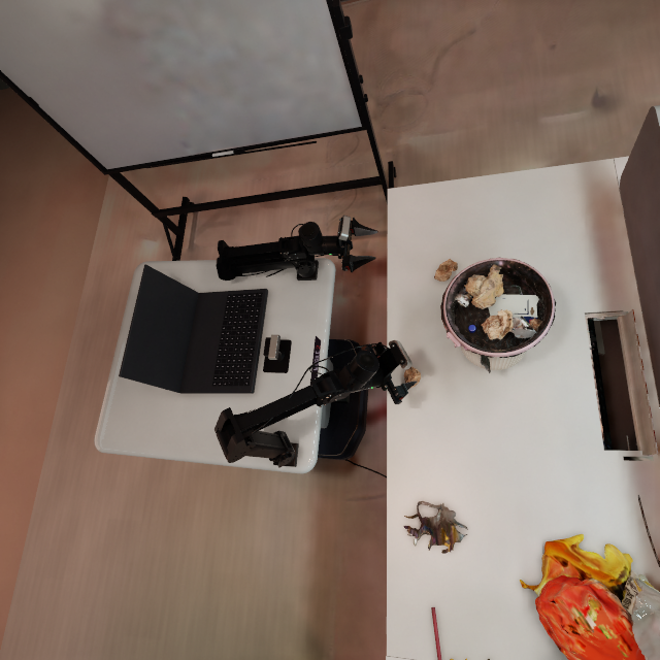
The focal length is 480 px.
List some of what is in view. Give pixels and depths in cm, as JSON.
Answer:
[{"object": "crumpled paper trash", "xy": [494, 331], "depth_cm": 112.7}, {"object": "round pink-rimmed container", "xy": [453, 335], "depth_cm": 116.3}, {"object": "laptop", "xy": [187, 334], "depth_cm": 163.0}, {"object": "dark torn wrapper", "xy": [438, 525], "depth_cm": 125.0}]

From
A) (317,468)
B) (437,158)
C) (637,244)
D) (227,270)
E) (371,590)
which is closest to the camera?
(637,244)

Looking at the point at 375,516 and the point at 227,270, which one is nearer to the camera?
the point at 227,270

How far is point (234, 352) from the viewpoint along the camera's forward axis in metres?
1.577

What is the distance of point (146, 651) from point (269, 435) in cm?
152.5

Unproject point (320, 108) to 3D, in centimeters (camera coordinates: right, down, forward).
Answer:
(-3.6, -81.5, 178.0)

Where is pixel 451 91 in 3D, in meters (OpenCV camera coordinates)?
(0.658, -1.296, 2.622)

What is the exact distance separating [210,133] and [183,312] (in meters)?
0.781

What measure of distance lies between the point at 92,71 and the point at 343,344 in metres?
1.393

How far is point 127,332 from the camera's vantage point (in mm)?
1737

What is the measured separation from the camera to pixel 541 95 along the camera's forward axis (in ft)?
8.059

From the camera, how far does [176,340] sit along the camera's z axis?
158.7cm

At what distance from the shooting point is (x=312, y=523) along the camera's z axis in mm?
2072

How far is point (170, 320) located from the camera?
5.152ft

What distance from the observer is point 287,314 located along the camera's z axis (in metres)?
1.596

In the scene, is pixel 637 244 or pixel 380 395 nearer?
pixel 637 244

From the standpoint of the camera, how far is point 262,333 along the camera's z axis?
1.589 meters

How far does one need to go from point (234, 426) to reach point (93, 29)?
1.352 meters
